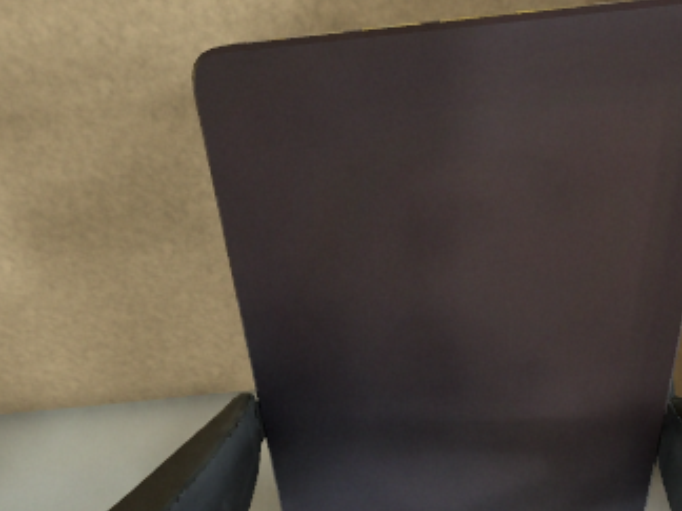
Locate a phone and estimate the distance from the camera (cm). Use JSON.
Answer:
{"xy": [474, 194], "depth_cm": 6.7}

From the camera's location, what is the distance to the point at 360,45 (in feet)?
0.196

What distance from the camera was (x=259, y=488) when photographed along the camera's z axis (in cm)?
19.7

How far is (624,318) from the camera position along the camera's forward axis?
7.2cm

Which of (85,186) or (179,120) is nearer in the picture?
(179,120)

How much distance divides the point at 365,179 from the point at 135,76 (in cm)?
12.5

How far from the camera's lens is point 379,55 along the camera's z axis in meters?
0.060

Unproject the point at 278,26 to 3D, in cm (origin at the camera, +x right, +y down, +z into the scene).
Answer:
(-1.9, -7.5, 14.3)

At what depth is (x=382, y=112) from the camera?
6.4 cm

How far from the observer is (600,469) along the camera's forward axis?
9.1 centimetres

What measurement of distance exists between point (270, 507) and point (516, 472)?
4.58 inches

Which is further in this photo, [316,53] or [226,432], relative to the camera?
[226,432]

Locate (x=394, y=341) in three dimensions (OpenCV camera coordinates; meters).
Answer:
(0.011, 0.014, 0.086)

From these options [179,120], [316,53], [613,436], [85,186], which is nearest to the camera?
[316,53]

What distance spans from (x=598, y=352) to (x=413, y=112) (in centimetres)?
5.3

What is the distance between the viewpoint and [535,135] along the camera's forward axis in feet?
0.196

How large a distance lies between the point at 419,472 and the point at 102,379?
0.606 ft

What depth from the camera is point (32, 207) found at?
198 mm
